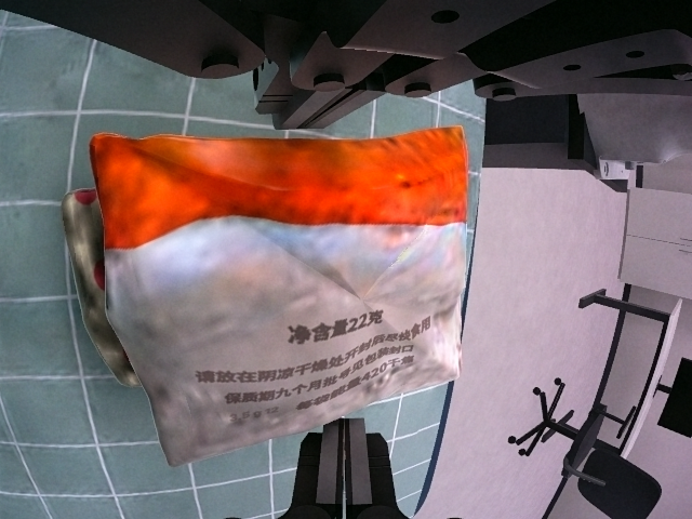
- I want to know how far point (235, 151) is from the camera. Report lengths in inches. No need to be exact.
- 3 in
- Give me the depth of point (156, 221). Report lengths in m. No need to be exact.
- 0.07 m
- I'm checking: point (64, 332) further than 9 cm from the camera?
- yes
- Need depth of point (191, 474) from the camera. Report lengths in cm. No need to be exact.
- 16 cm
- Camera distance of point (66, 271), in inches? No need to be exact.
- 4 in
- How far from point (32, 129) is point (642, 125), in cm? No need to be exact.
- 45 cm
